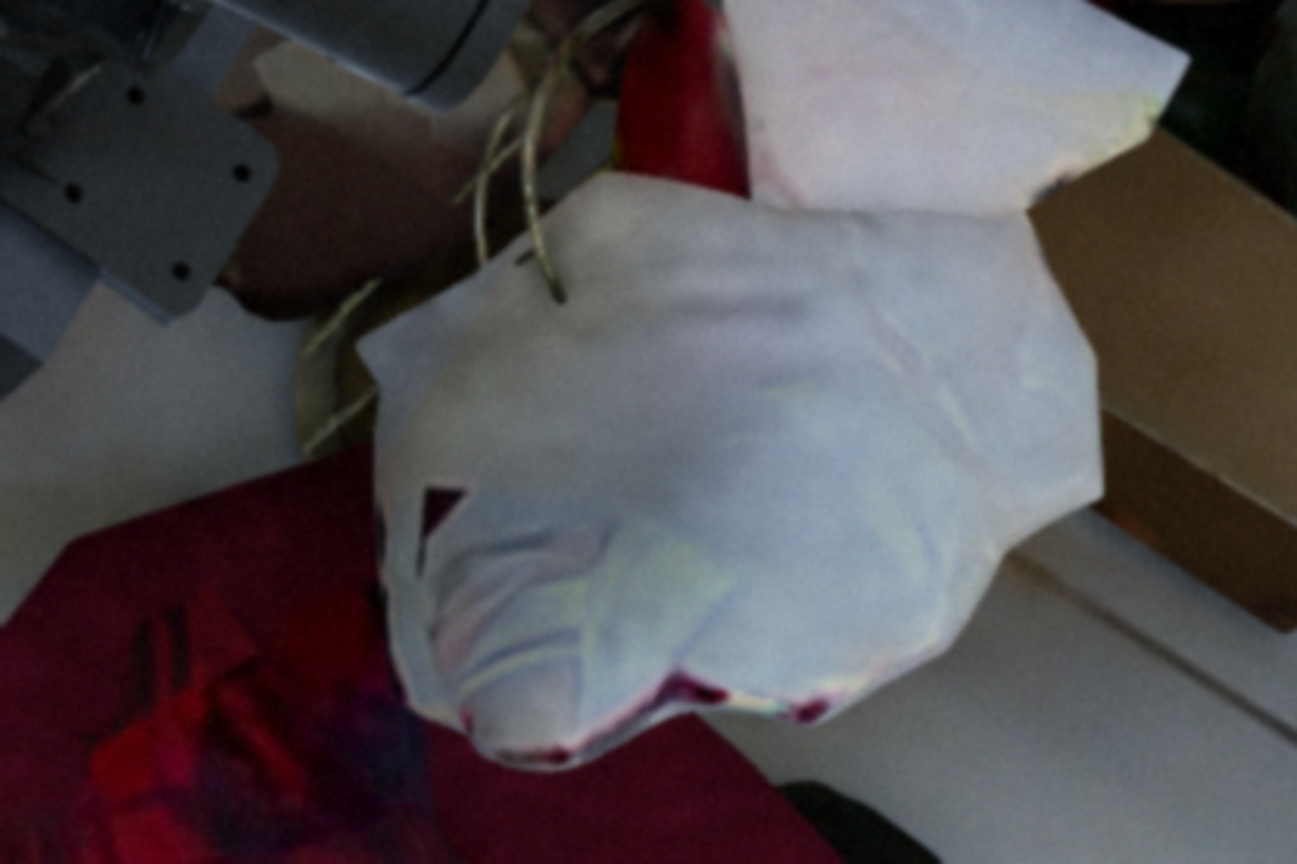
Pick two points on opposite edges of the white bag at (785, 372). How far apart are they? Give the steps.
Real size ≈ 21.8 cm
Edge pixels: (566, 196), (1007, 551)
Size in the image = √((1007 - 566)² + (551 - 196)²) = 566 px
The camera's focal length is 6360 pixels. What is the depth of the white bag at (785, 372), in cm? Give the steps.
Distance from the camera = focal length · real size / size in the image = 6360 · 21.8 / 566 = 245.0 cm
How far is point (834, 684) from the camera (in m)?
2.361
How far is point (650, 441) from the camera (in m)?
2.392
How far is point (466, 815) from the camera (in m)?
2.529
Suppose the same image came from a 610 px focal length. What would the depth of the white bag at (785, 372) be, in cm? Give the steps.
Distance from the camera = focal length · real size / size in the image = 610 · 21.8 / 566 = 23.5 cm
